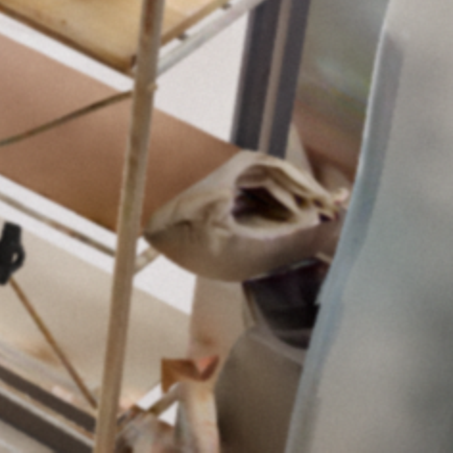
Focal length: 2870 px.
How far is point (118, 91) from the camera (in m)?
3.67
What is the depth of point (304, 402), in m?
3.13
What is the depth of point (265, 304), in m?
3.20
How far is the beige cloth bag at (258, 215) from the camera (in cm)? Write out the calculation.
Physical size ≈ 18.0 cm
Endpoints: (184, 268), (313, 178)
Apparent size = √((313 − 184)² + (268 − 178)²) = 157 px
Depth = focal length × physical size / apparent size = 2870 × 18.0 / 157 = 329.0 cm
